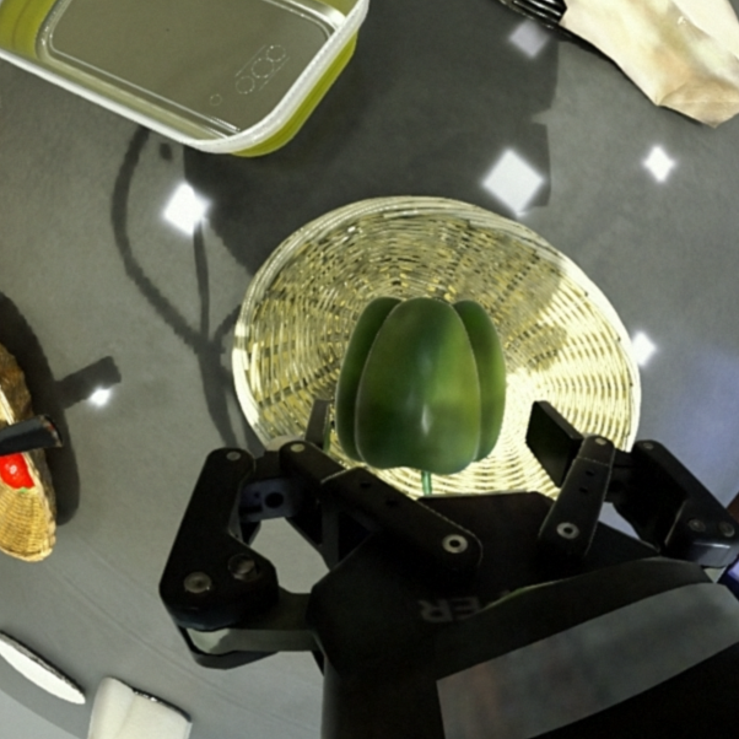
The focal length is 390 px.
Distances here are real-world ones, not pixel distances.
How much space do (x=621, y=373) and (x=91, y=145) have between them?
13.39 inches

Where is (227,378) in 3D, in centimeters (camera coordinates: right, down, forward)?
(-8.4, 0.6, 22.5)

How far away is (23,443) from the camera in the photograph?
172 millimetres

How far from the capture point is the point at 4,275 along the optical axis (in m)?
0.19

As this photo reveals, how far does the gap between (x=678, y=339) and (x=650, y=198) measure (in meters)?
0.11

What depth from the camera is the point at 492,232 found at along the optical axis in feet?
0.51

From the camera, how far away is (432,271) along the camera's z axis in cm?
20.2

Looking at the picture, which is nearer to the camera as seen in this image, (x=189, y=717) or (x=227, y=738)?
(x=189, y=717)

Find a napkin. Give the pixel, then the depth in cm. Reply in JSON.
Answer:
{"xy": [636, 16], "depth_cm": 14.0}

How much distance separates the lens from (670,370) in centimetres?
23.8

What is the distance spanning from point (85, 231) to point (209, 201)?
88mm

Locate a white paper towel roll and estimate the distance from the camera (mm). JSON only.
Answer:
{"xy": [136, 723], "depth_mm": 352}

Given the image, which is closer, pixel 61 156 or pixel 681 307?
pixel 61 156

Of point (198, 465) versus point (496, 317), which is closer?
point (496, 317)

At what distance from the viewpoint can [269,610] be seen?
66 millimetres

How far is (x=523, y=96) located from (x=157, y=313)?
9.79 inches

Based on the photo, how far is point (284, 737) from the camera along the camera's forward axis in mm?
462

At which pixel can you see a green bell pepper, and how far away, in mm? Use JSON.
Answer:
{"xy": [441, 355], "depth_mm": 149}

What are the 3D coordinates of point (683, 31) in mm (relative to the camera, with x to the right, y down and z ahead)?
(216, -220, 131)

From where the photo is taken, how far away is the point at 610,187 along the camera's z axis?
19.2 cm
